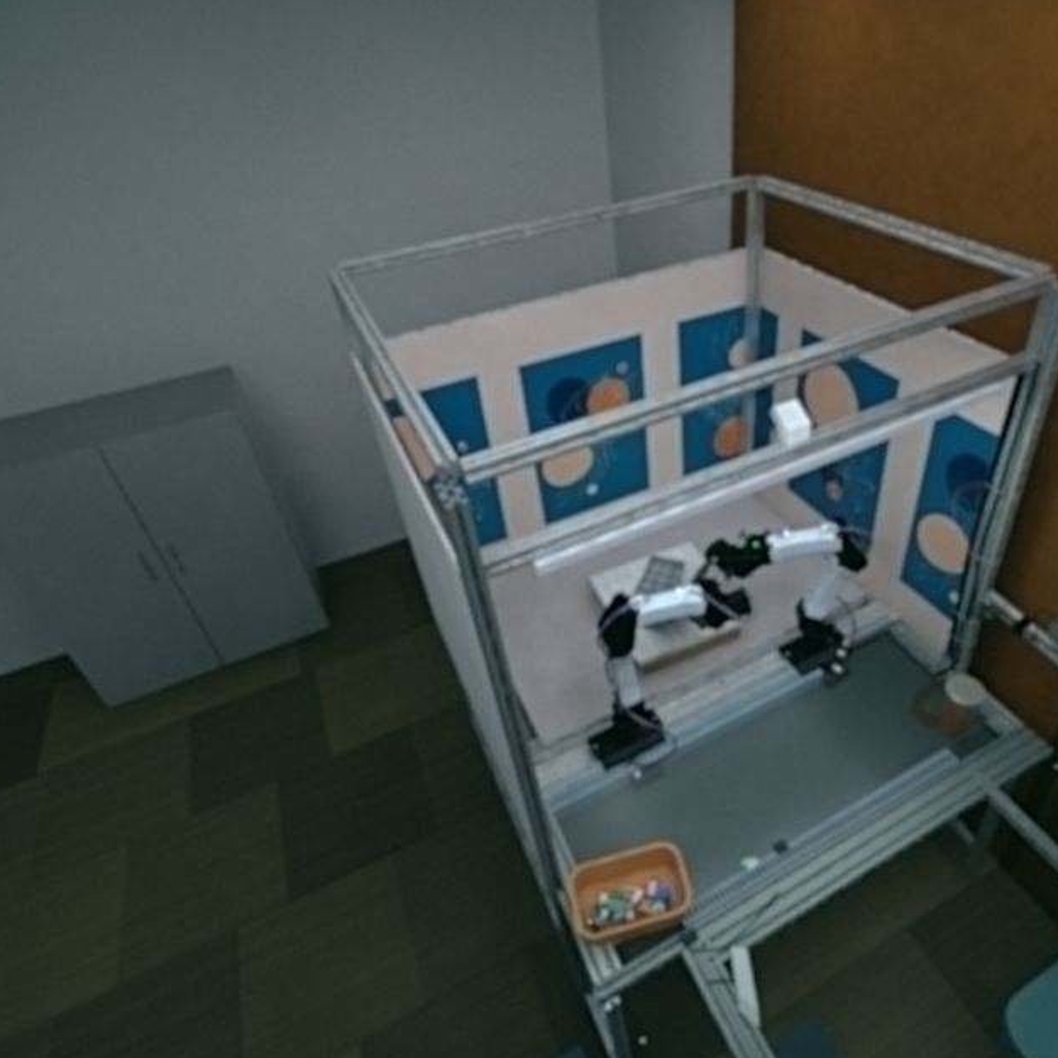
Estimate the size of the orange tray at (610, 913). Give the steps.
Real size ≈ 24.9 cm
Opposite edges: (574, 910), (687, 878)
Size in pixels = sqrt((687 - 574)^2 + (910 - 878)^2) = 117 px
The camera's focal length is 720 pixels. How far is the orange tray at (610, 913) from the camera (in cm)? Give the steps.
Depth = focal length * real size / size in pixels = 720 * 24.9 / 117 = 153.2 cm
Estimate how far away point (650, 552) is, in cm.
251.2
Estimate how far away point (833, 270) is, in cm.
217.0
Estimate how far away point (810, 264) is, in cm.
226.0
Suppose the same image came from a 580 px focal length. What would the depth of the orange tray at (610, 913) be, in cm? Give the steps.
Depth = focal length * real size / size in pixels = 580 * 24.9 / 117 = 123.4 cm
